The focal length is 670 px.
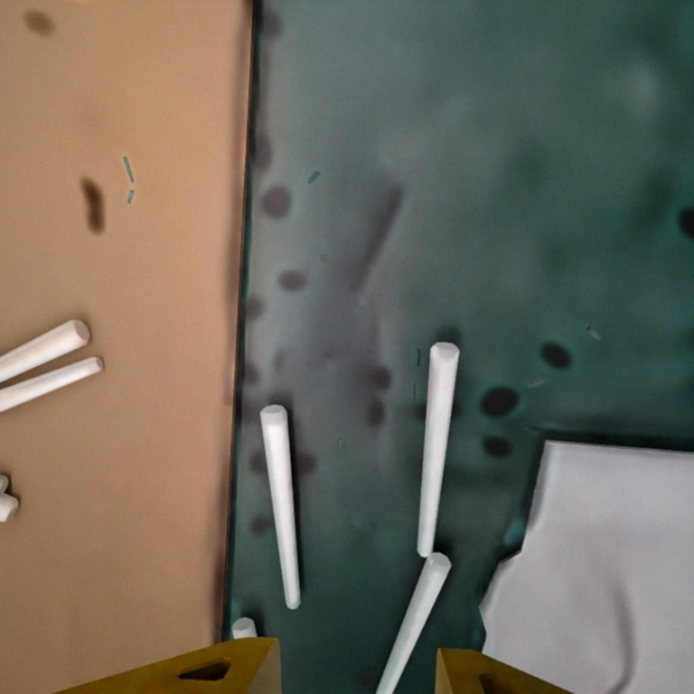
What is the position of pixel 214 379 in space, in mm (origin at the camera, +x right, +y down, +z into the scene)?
(-29, 7, 145)

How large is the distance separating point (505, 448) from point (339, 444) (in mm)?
37

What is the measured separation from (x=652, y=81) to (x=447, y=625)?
0.130 meters

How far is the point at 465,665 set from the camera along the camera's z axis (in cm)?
8.0

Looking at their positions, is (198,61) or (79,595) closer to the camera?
(198,61)

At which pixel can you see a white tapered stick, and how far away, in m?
[444, 373], 0.139 m

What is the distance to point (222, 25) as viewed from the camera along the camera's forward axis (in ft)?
0.404

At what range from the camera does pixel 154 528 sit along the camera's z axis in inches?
6.22

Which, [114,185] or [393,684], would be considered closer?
[114,185]

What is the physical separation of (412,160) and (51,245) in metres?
0.077

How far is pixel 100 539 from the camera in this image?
161mm

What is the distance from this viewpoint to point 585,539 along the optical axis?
0.151 meters

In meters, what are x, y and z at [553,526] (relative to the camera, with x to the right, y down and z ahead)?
(0.046, 0.040, 0.150)

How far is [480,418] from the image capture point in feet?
0.487

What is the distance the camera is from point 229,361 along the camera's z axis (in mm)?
143

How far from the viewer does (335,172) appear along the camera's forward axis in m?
0.135

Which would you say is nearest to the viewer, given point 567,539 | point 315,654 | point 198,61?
point 198,61

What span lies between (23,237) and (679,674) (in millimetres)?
179
